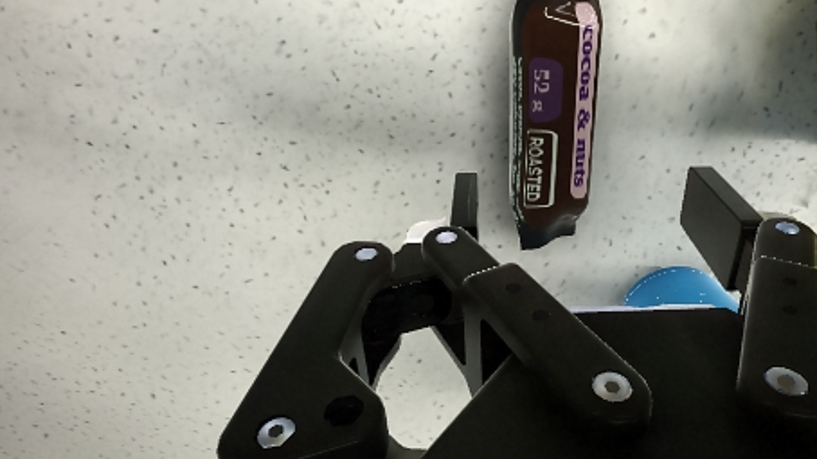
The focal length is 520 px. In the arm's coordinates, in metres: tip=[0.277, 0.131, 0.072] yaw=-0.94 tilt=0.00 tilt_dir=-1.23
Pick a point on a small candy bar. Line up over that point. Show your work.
Small candy bar: at (540, 44)
Spot straight below the gripper: (554, 131)
Error right in the image ≈ -0.006 m
Error up in the image ≈ 0.037 m
Image right, in the arm's axes = (cos(yaw), sin(yaw)) = (cos(-0.94), sin(-0.94)) = (0.590, -0.808)
Image up, in the arm's axes = (-sin(yaw), cos(yaw)) = (0.808, 0.590)
Move = error right × image right + error up × image up = -0.006 × (0.590, -0.808) + 0.037 × (0.808, 0.590) = (0.026, 0.027) m
Goal = tip + move = (0.277, 0.131) + (0.026, 0.027) = (0.303, 0.158) m
Length of the move = √(0.026² + 0.027²) = 0.037 m
Lined up before the move (within 0.02 m)? 0.037 ≥ 0.02, so no
